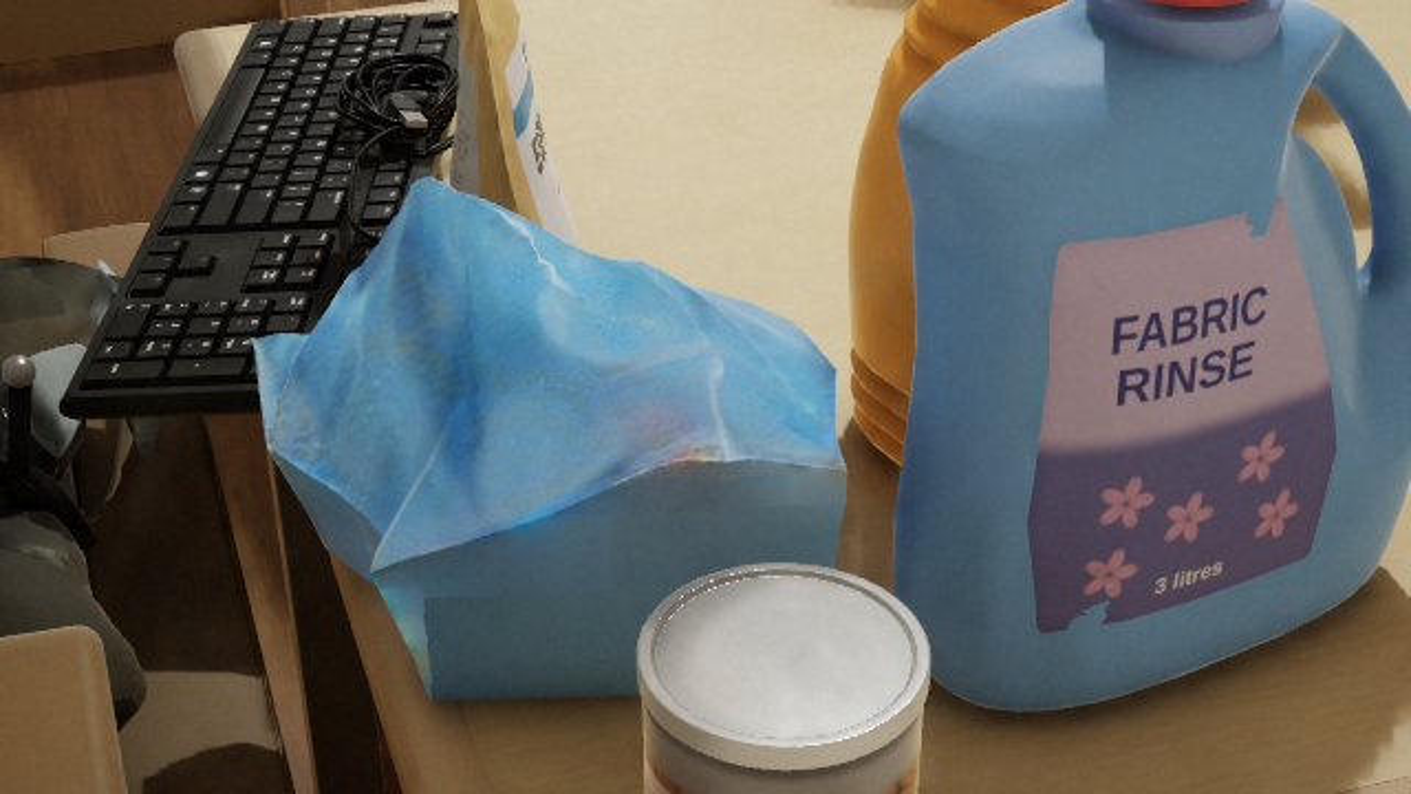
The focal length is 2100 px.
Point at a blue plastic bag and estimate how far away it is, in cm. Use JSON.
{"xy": [439, 457], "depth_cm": 78.2}
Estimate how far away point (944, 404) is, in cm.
74.1
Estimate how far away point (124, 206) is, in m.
2.869
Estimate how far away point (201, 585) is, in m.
1.000
